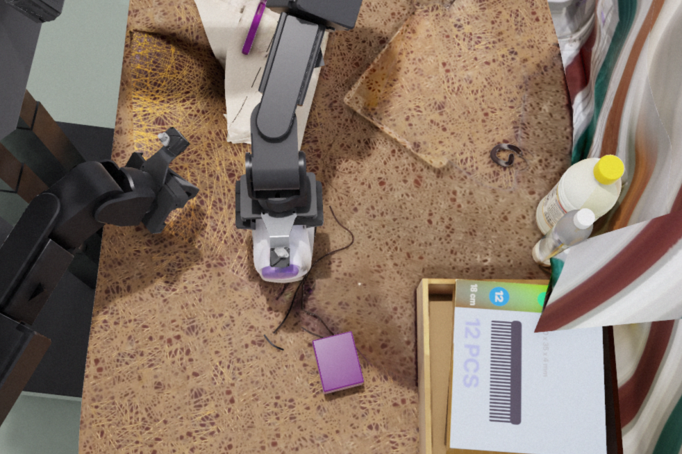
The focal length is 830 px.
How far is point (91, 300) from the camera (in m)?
1.802
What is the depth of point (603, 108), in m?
1.366
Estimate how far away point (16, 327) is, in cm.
97.4
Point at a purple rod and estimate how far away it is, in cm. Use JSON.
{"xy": [250, 35], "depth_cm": 143.2}
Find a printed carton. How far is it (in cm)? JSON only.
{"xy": [503, 359], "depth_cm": 120.4}
